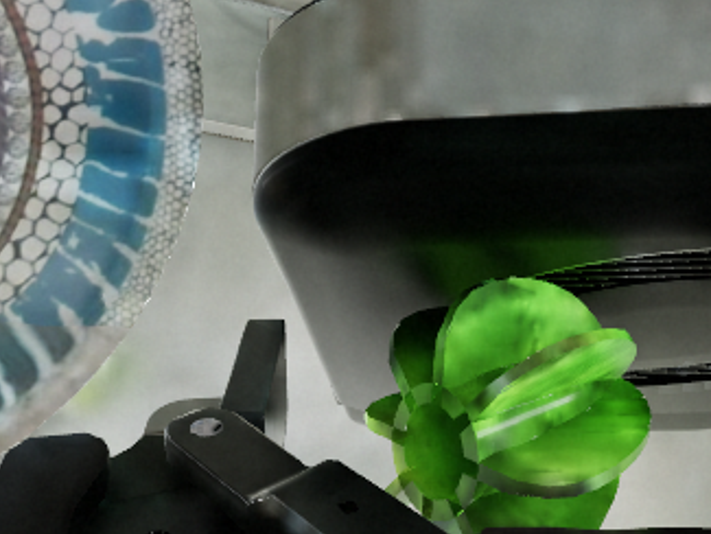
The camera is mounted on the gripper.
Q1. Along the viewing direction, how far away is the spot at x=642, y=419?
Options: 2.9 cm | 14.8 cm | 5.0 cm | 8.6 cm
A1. 14.8 cm

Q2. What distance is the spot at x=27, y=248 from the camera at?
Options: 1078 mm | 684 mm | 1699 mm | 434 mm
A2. 434 mm

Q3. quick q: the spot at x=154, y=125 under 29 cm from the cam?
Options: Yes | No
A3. No

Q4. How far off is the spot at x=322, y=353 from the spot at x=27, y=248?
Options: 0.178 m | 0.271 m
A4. 0.271 m

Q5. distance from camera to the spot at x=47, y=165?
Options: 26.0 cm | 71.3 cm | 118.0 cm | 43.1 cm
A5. 43.1 cm

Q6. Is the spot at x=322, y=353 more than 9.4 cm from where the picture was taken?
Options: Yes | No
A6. Yes

